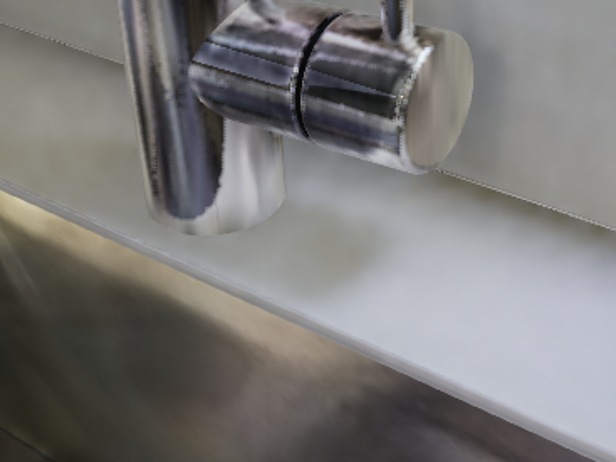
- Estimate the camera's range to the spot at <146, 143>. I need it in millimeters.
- approximately 450 mm
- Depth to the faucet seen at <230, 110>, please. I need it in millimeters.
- approximately 424 mm
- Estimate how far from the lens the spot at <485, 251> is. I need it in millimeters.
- approximately 441 mm
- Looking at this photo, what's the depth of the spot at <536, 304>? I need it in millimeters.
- approximately 414 mm
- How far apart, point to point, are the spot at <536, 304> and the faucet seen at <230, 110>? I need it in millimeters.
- approximately 118 mm
